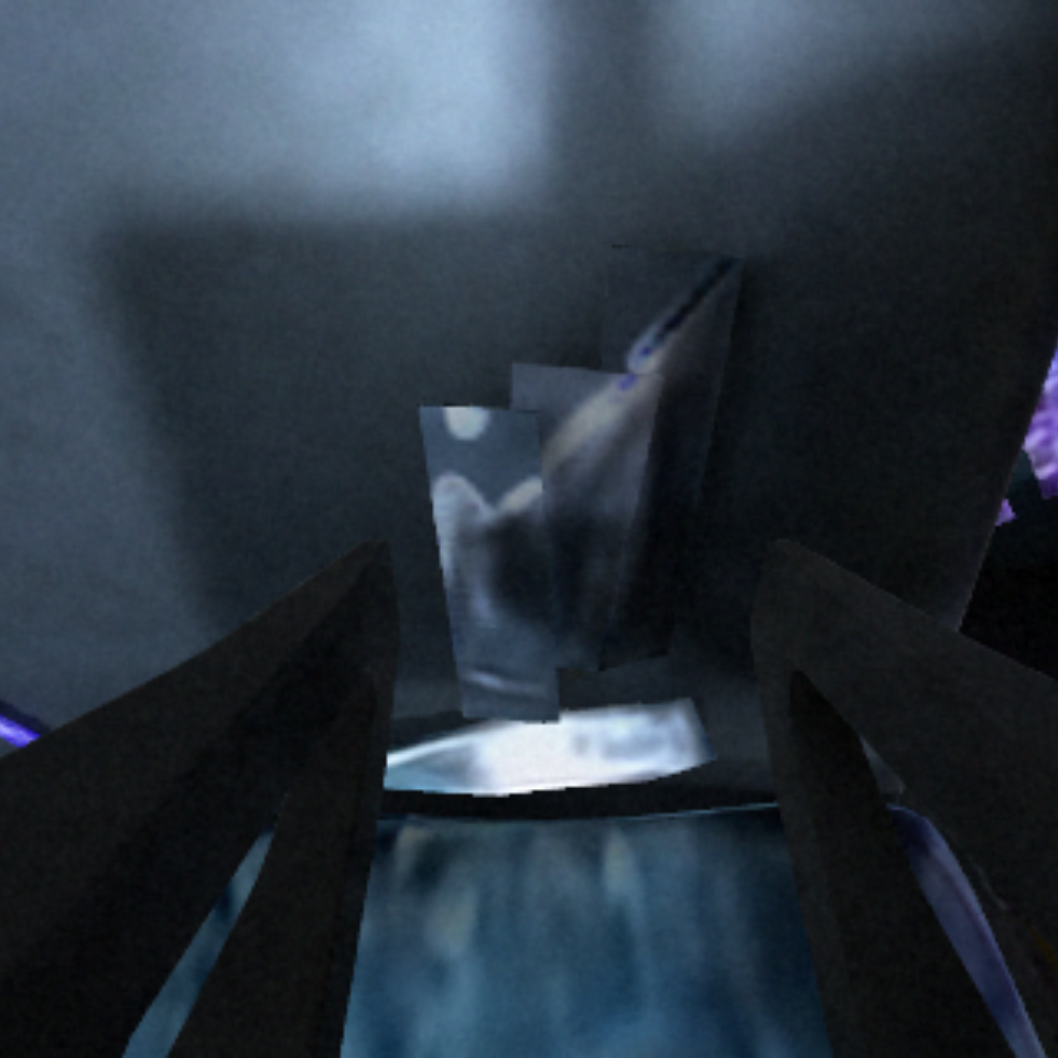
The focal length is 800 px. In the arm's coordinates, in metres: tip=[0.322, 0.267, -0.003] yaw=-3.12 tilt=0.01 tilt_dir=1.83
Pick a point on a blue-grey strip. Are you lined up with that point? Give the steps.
Blue-grey strip: at (507, 547)
Going straight down, the gripper lands at: (573, 540)
Gap right in the image ≈ -0.008 m
Gap up in the image ≈ -0.002 m
Image right, in the arm's axes = (cos(yaw), sin(yaw)) = (cos(-3.12), sin(-3.12)) = (-1.000, -0.022)
Image up, in the arm's axes = (-sin(yaw), cos(yaw)) = (0.022, -1.000)
Move = gap right × image right + gap up × image up = -0.008 × (-1.000, -0.022) + (-0.002) × (0.022, -1.000) = (0.008, 0.002) m
New position = tip + move = (0.322, 0.267) + (0.008, 0.002) = (0.330, 0.269) m
Length of the move = √(0.008² + 0.002²) = 0.008 m
Lined up (within 0.02 m)? 0.008 < 0.02, so yes
